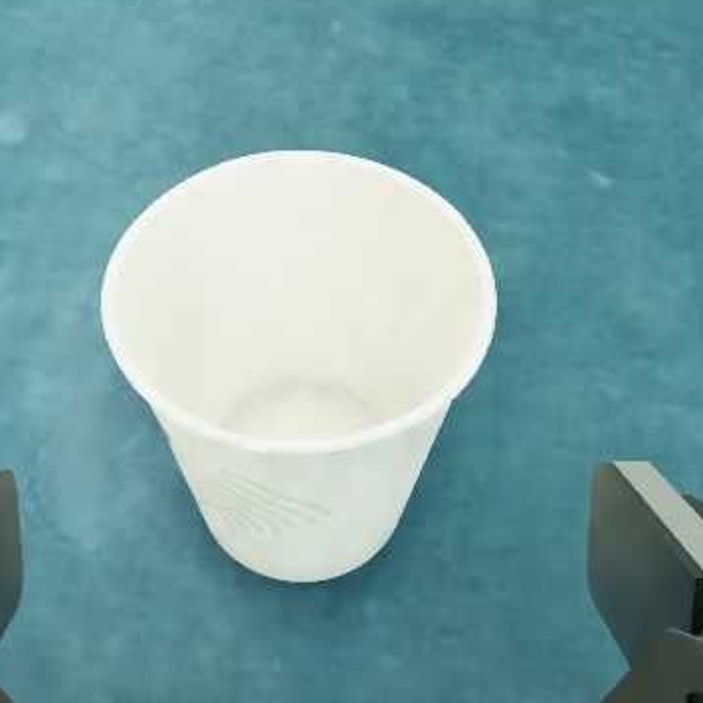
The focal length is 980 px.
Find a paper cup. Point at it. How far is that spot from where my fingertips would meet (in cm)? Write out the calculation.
Where the fingertips would meet: at (302, 508), depth ≈ 15.2 cm
Paper cup: at (244, 369), depth ≈ 25.6 cm
Forward = object depth - fingertip depth = 25.6 - 15.2 = 10.4 cm
Right of the fingertips ≈ -1.1 cm
Down from the fingertips ≈ -1.5 cm
Distance = √(forward² + right² + down²) = √(10.4² + (-1.1)² + (-1.5)²) = 10.6 cm
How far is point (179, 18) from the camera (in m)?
0.376
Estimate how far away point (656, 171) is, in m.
0.318
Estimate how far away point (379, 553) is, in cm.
24.4
